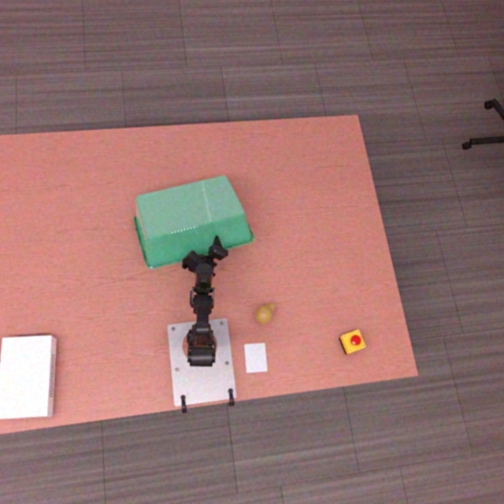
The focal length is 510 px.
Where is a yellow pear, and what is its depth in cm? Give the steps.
Location: (263, 312)
Opposite edges: (256, 318), (274, 310)
Apparent size = √((274 - 256)² + (318 - 310)²) = 20 px
Actual size ≈ 7.7 cm
Depth = focal length × actual size / apparent size = 510 × 7.7 / 20 = 196.3 cm
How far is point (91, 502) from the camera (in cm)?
233.0
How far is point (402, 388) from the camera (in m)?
2.657
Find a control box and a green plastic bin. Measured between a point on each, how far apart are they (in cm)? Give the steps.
Control box: pixel (31, 381), depth ≈ 170.3 cm
Green plastic bin: pixel (209, 203), depth ≈ 186.0 cm
Gap across the image ≈ 83.5 cm
Depth gap = 186.0 - 170.3 = 15.7 cm
Total distance = √(gap across the image² + depth gap²) = √(83.5² + 15.7²) = 85.0 cm
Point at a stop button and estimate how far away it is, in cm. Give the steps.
Location: (356, 339)
Opposite edges: (341, 346), (362, 338)
Apparent size = √((362 - 341)² + (346 - 338)²) = 22 px
Actual size ≈ 8.6 cm
Depth = focal length × actual size / apparent size = 510 × 8.6 / 22 = 199.4 cm
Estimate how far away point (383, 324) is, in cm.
198.4
